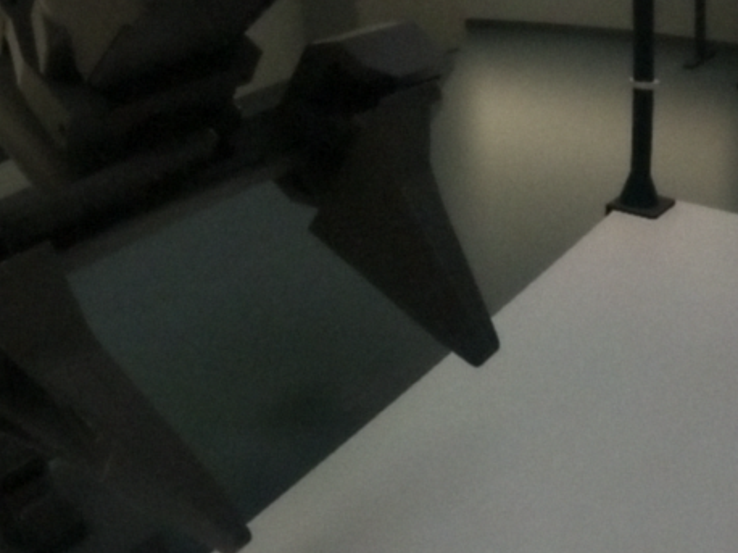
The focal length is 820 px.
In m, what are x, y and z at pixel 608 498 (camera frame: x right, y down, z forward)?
(0.175, 0.153, 0.556)

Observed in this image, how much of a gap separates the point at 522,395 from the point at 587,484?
4.78 inches

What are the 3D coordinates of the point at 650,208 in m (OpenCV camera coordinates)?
(0.358, -0.093, 1.004)

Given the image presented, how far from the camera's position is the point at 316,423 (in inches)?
76.44

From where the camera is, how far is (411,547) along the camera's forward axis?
0.530 meters

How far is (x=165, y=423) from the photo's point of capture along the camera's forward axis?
161mm

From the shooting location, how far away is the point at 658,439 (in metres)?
0.610

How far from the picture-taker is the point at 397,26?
241 mm

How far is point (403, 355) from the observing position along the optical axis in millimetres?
2183

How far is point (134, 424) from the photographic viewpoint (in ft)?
0.517

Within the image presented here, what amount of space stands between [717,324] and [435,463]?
0.342m

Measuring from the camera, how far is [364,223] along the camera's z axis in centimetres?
23.9

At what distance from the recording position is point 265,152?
225 millimetres

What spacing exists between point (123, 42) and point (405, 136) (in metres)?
0.087

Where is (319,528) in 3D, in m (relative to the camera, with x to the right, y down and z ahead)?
(-0.033, 0.176, 0.555)

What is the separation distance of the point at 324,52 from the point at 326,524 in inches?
15.98
